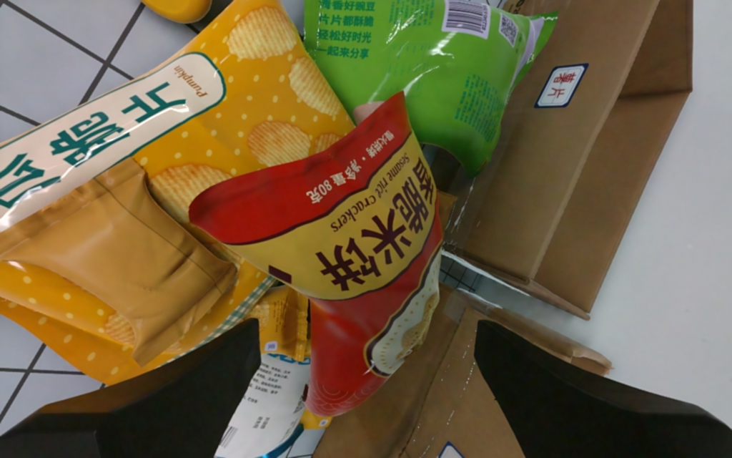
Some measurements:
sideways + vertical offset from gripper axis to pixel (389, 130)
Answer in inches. right: 0.5 in, up: 4.0 in
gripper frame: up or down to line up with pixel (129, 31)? up
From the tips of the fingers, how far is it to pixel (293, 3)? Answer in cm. 23.5 cm
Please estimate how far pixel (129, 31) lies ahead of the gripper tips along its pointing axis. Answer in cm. 6.0 cm
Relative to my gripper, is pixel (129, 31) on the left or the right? left
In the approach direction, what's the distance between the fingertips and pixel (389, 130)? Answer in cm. 5.0 cm
